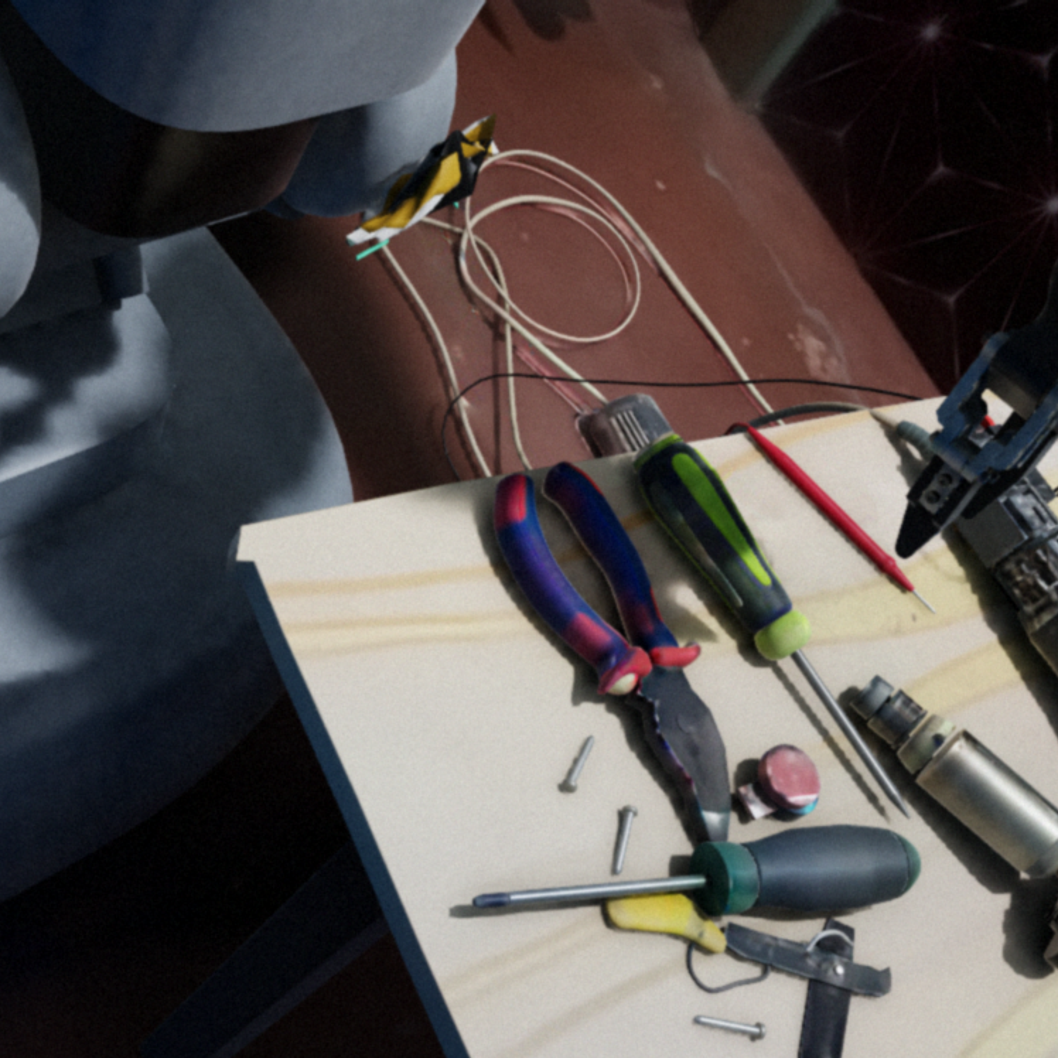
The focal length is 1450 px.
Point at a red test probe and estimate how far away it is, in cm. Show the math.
Pixel: (877, 557)
Opposite edges: (749, 427), (935, 613)
Size in the image = sqrt((935 - 749)^2 + (613 - 427)^2) = 263 px
Actual size: about 14.1 cm
Distance = focal length * actual size / size in the image = 1450 * 14.1 / 263 = 77.7 cm
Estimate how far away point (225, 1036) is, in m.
0.85
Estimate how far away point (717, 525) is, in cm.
70.2
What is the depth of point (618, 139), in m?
1.75
